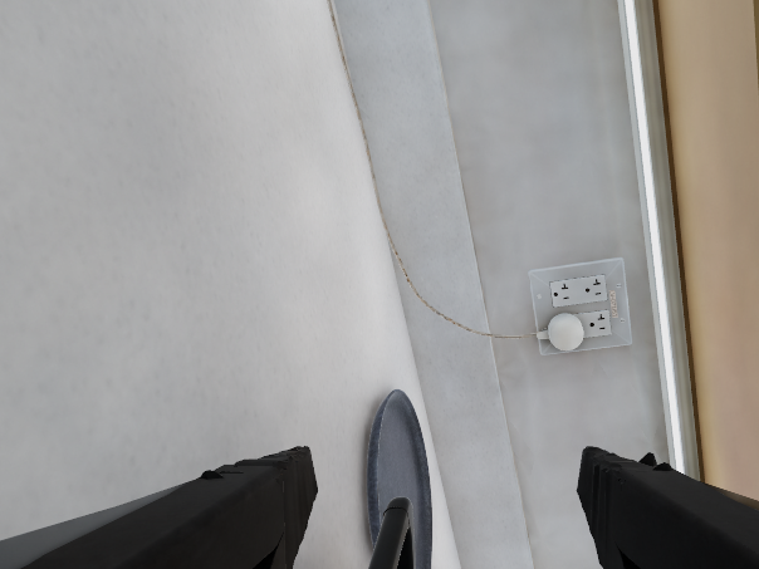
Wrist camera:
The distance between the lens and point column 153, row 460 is 10.9 inches.
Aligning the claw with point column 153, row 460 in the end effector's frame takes 5.2 inches to the left and 3.4 inches down.
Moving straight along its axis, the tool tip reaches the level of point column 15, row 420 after 3.2 inches.
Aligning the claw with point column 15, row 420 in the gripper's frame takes 5.8 inches to the left and 1.4 inches down.
